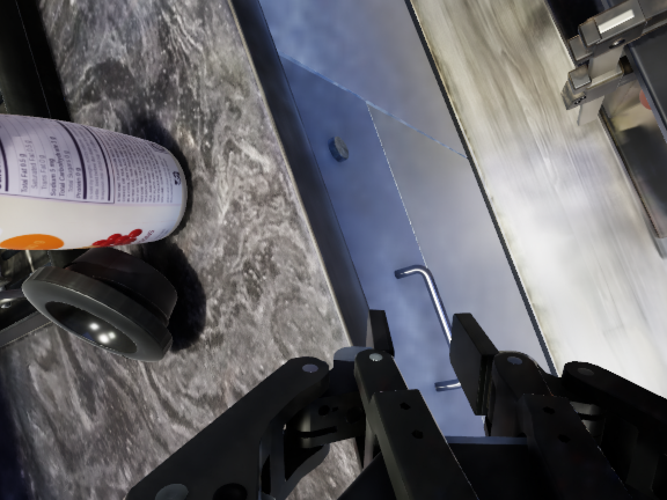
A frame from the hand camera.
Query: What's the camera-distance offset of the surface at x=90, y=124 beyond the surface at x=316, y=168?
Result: The surface at x=90, y=124 is more remote from the camera than the surface at x=316, y=168 by 0.064 m.
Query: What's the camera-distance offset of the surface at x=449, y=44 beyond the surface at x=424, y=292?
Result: The surface at x=449, y=44 is more remote from the camera than the surface at x=424, y=292 by 0.628 m.
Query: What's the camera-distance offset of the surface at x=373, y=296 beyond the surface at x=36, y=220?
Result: The surface at x=373, y=296 is more remote from the camera than the surface at x=36, y=220 by 0.094 m.
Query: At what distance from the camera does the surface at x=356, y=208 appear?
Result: The z-distance from the camera to the surface at x=356, y=208 is 0.337 m.
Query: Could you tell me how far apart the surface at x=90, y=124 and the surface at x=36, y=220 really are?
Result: The 3D distance between the surface at x=90, y=124 and the surface at x=36, y=220 comes to 0.160 m.
